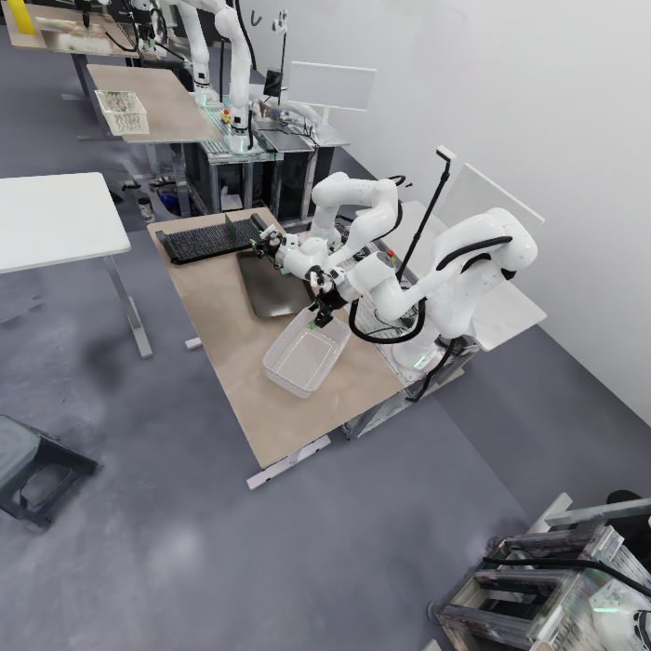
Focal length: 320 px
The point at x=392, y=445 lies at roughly 6.5 feet from the camera.
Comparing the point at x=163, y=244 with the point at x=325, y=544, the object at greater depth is the point at x=325, y=544.
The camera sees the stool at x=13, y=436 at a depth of 4.1 feet.
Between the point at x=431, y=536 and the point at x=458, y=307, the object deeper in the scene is the point at x=431, y=536.
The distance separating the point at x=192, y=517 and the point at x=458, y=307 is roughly 5.2 feet.
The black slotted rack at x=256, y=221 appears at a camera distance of 5.2 feet.
